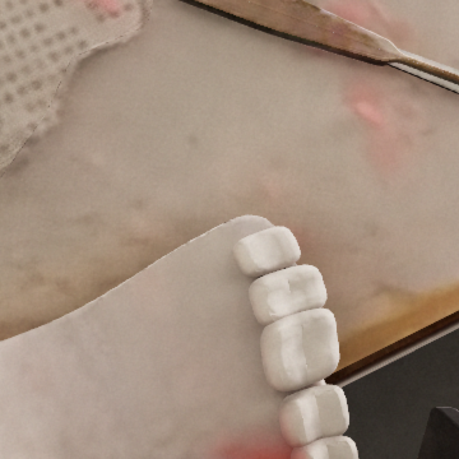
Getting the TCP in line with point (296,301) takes 2.7 cm right and 1.6 cm up.
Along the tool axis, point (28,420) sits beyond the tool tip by 0.8 cm.
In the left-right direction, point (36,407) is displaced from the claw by 1.3 cm left.
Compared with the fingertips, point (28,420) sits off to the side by 1.4 cm left.
